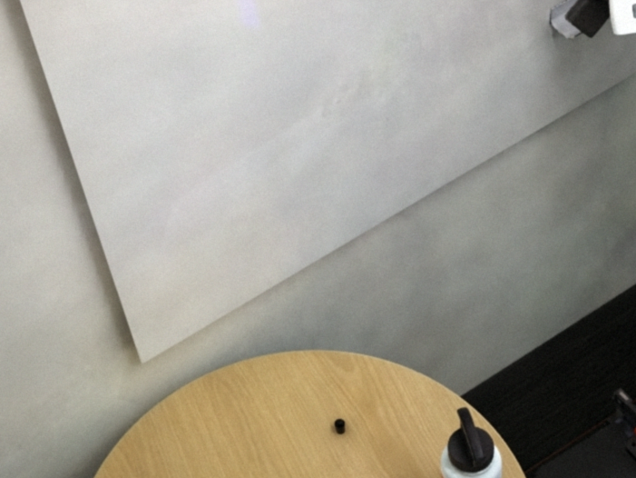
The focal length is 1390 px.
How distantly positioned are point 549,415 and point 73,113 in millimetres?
1627

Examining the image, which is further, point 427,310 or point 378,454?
point 427,310

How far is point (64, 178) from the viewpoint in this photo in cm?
199.9

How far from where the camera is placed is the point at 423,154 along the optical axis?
2.432 meters

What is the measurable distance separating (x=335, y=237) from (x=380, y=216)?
98 mm

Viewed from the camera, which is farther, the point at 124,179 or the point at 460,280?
the point at 460,280

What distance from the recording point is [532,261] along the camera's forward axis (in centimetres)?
297.5

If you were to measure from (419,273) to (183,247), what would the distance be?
673 mm

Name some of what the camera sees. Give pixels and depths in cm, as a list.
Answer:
- black lid (476,449): 200.7 cm

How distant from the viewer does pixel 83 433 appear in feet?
7.944

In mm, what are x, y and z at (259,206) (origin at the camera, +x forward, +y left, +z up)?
(2257, 95, 52)

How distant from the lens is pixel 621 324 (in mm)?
3289

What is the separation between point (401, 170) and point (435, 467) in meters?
0.512

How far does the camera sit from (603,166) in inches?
113.83

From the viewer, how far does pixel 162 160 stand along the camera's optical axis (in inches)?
80.83

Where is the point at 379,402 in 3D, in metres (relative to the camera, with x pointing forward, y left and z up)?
(2.402, -0.106, -0.281)

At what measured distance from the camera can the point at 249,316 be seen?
249.2 cm
